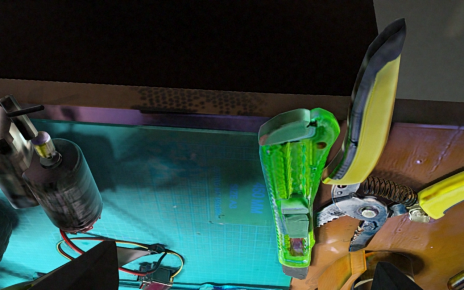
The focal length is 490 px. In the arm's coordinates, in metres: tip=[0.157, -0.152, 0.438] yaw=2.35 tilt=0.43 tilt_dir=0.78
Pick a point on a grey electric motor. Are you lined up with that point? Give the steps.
Grey electric motor: pixel (72, 198)
Where the gripper would land: above the picture
Error right in the picture ≈ -0.084 m
Error up in the picture ≈ -0.097 m
Picture right, in the arm's axes = (cos(yaw), sin(yaw)) = (cos(2.35), sin(2.35)) = (-0.703, 0.711)
Picture up, in the arm's axes = (-sin(yaw), cos(yaw)) = (-0.711, -0.703)
Move = error right * picture right + error up * picture up = -0.084 * (-0.703, 0.711) + (-0.097) * (-0.711, -0.703) = (0.128, 0.008) m
Goal = tip + move = (0.157, -0.152) + (0.128, 0.008) = (0.285, -0.144) m
Distance to move = sqrt(0.128^2 + 0.008^2) = 0.128 m
Lined up (within 0.02 m)? 0.128 >= 0.02, so no
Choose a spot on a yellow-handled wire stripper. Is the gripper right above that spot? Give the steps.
Yellow-handled wire stripper: pixel (364, 151)
Where the gripper would land: above the picture
Error right in the picture ≈ 0.051 m
Error up in the picture ≈ -0.066 m
Picture right, in the arm's axes = (cos(yaw), sin(yaw)) = (cos(2.35), sin(2.35)) = (-0.703, 0.711)
Picture up, in the arm's axes = (-sin(yaw), cos(yaw)) = (-0.711, -0.703)
Move = error right * picture right + error up * picture up = 0.051 * (-0.703, 0.711) + (-0.066) * (-0.711, -0.703) = (0.011, 0.083) m
Goal = tip + move = (0.157, -0.152) + (0.011, 0.083) = (0.168, -0.069) m
Distance to move = sqrt(0.011^2 + 0.083^2) = 0.084 m
Lined up (within 0.02 m)? 0.084 >= 0.02, so no
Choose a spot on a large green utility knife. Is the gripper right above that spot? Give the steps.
Large green utility knife: pixel (291, 178)
Where the gripper would land: above the picture
Error right in the picture ≈ 0.022 m
Error up in the picture ≈ -0.099 m
Picture right, in the arm's axes = (cos(yaw), sin(yaw)) = (cos(2.35), sin(2.35)) = (-0.703, 0.711)
Picture up, in the arm's axes = (-sin(yaw), cos(yaw)) = (-0.711, -0.703)
Move = error right * picture right + error up * picture up = 0.022 * (-0.703, 0.711) + (-0.099) * (-0.711, -0.703) = (0.055, 0.085) m
Goal = tip + move = (0.157, -0.152) + (0.055, 0.085) = (0.212, -0.067) m
Distance to move = sqrt(0.055^2 + 0.085^2) = 0.101 m
Lined up (within 0.02 m)? 0.101 >= 0.02, so no
